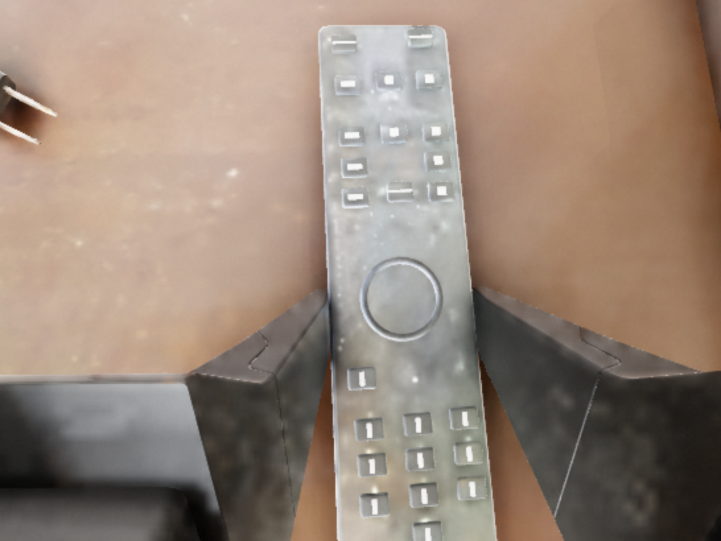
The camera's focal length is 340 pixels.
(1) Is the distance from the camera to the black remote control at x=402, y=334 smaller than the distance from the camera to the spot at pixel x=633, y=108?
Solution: yes
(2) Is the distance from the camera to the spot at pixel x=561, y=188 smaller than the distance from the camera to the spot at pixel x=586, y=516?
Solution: no
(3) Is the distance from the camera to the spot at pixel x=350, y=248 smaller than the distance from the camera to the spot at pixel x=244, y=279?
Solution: yes
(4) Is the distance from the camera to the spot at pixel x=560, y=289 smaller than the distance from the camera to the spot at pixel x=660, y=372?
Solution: no
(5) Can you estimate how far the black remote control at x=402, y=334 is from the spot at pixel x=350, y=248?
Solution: approximately 0.028 m
